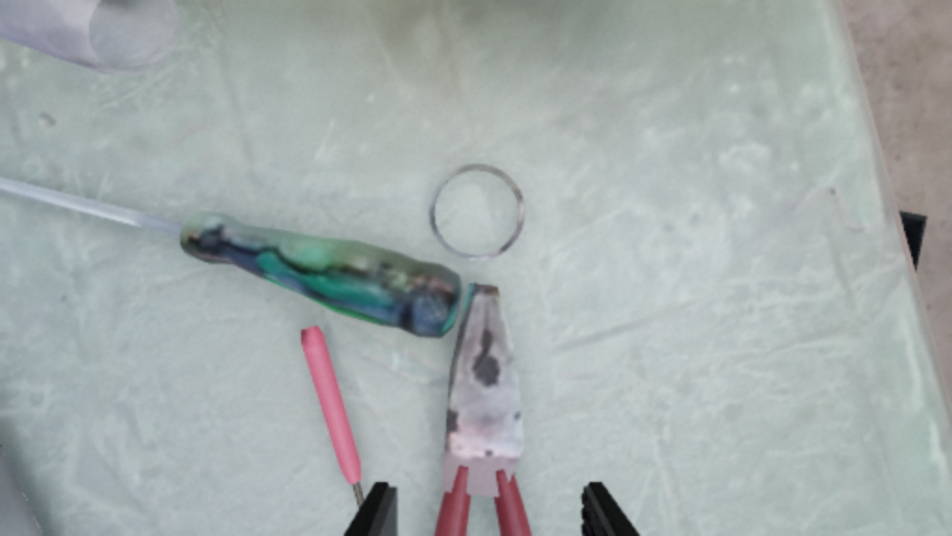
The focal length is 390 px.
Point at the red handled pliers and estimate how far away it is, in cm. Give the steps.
Pixel: (478, 397)
Edge pixels: (482, 282), (482, 494)
Apparent span = 494 - 282 = 212 px
Actual span ≈ 9.1 cm
Depth = focal length * actual span / apparent span = 390 * 9.1 / 212 = 16.7 cm
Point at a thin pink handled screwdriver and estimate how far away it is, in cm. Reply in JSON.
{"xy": [324, 363], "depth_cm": 17.4}
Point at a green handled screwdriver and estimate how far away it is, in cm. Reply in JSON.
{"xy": [374, 283], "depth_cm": 15.2}
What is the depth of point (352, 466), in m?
0.174
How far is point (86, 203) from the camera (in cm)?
17.2
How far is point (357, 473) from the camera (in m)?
0.176
